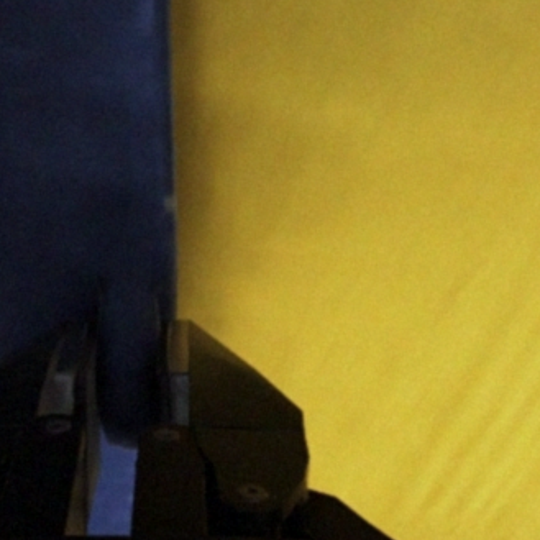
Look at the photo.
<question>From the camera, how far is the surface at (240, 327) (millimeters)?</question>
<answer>192 mm</answer>
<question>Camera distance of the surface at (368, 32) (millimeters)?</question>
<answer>155 mm</answer>
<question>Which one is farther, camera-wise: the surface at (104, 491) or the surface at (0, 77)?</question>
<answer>The surface at (104, 491)</answer>
